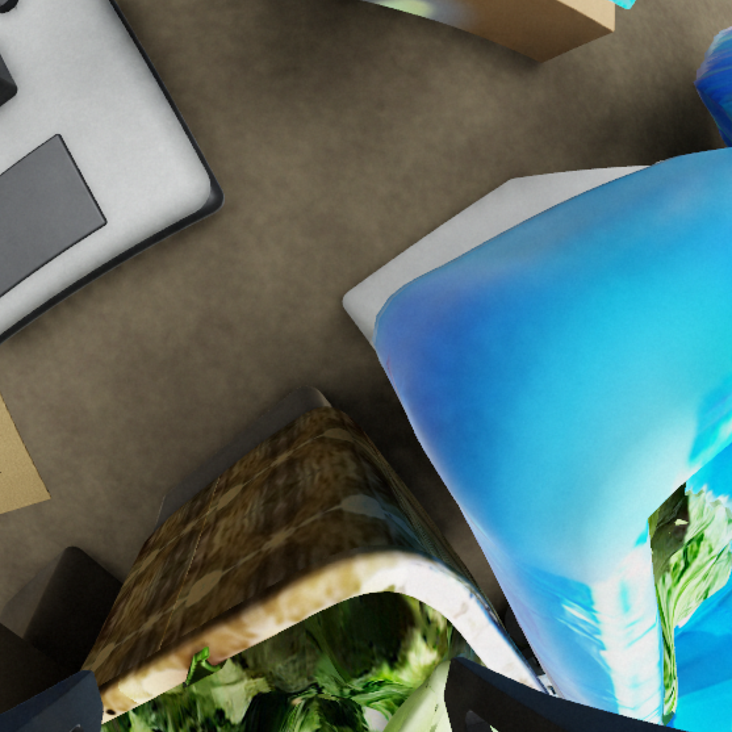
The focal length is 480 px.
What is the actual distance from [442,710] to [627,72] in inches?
45.80

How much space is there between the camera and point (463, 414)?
199mm

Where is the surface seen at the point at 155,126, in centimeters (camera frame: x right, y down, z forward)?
(-24.2, -31.7, 51.8)

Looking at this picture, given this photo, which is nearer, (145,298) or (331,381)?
(145,298)

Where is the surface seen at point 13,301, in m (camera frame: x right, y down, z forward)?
(-0.466, -0.114, 0.524)

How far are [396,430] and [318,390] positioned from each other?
0.17 meters

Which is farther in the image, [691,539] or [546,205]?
[546,205]

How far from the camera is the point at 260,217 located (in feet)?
2.47

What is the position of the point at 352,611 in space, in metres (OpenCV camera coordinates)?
(-0.006, 0.194, 0.346)

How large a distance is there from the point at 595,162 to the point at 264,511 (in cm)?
90.3

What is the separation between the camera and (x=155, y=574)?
48.3cm

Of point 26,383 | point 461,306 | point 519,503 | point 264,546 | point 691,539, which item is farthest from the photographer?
point 26,383

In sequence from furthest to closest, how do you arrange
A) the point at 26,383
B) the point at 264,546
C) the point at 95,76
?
the point at 26,383 → the point at 95,76 → the point at 264,546

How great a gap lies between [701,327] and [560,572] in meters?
0.12

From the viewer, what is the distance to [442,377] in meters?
0.22

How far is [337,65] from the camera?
2.335 ft

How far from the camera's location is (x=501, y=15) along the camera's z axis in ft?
2.11

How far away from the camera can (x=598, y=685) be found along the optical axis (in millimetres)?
232

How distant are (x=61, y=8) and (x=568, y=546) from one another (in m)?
0.78

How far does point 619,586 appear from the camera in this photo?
17.4cm

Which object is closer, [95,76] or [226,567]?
[226,567]

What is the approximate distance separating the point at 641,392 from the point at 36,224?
0.65 meters

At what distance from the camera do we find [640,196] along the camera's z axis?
283 millimetres
